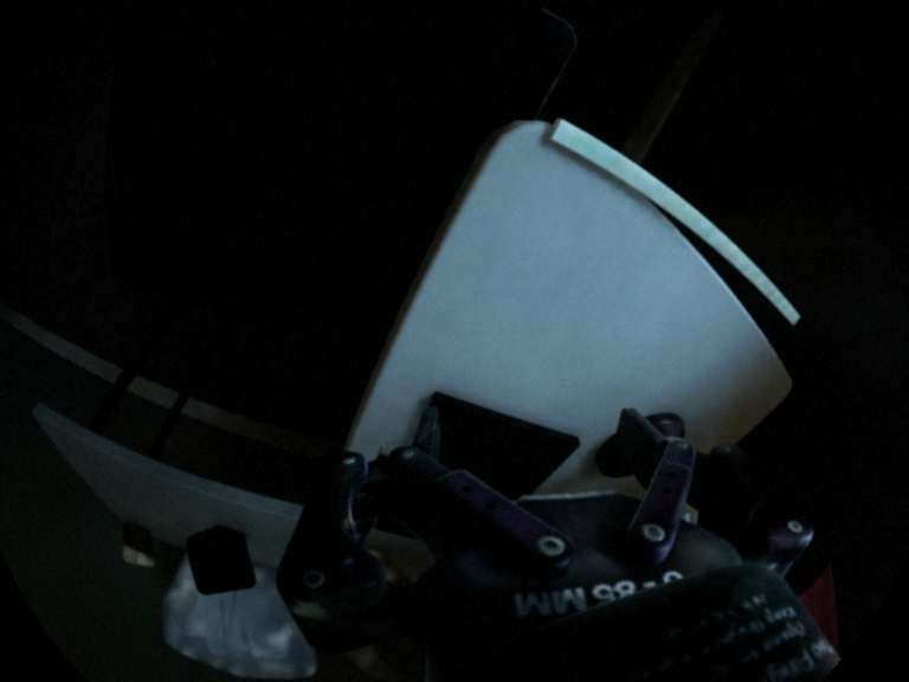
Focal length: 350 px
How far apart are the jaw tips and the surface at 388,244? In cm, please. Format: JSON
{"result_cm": 17.4}

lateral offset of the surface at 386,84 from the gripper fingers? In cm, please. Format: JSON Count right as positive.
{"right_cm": -8.5}

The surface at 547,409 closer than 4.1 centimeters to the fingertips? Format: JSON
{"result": false}

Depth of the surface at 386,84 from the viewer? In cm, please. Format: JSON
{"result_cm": 18.5}

